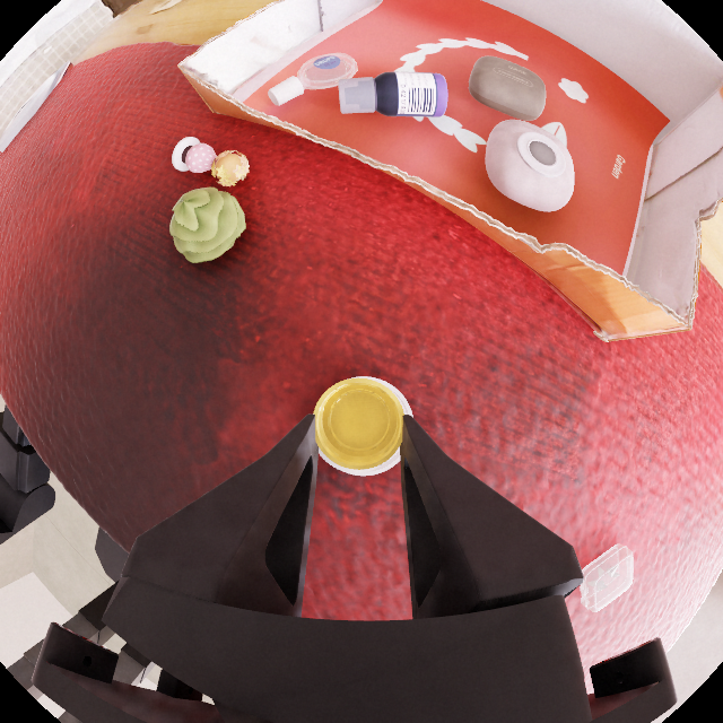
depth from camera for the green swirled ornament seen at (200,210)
About 4.7 inches.
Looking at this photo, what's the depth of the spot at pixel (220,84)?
About 5.6 inches.
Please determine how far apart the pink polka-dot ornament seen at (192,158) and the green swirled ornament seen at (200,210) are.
About 2.1 inches.
